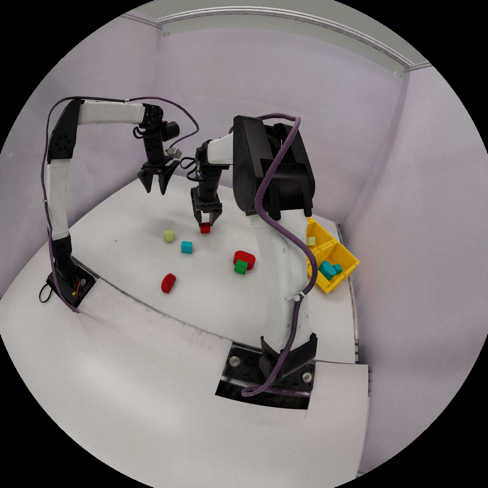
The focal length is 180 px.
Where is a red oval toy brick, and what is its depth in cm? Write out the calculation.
Pixel: (249, 257)
Edge pixels: (234, 256), (253, 264)
Apparent span = √((253 − 234)² + (264 − 256)²) = 21 px
Actual span ≈ 6.2 cm
Distance = focal length × actual span / apparent span = 180 × 6.2 / 21 = 53.1 cm
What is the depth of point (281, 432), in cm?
21.5
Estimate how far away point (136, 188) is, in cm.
76.6
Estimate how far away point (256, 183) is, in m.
0.176
